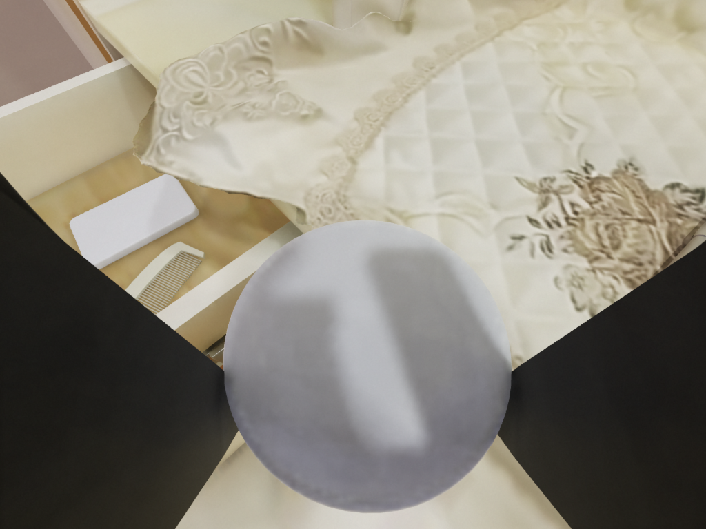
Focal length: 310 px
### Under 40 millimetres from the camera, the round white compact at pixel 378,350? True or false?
false

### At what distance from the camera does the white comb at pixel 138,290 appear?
In camera coordinates, the white comb at pixel 138,290 has a depth of 287 millimetres.

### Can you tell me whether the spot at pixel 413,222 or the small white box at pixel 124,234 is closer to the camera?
The spot at pixel 413,222 and the small white box at pixel 124,234 differ in depth, and the closer of them is the spot at pixel 413,222.

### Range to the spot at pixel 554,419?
The distance between the lens and the spot at pixel 554,419 is 62 millimetres.

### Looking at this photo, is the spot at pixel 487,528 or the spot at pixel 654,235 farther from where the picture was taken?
Depth comparison of the spot at pixel 487,528 and the spot at pixel 654,235: the farther is the spot at pixel 487,528.

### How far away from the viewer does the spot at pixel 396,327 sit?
The spot at pixel 396,327 lies at roughly 81 millimetres from the camera.

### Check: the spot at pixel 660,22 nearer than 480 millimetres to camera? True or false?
true

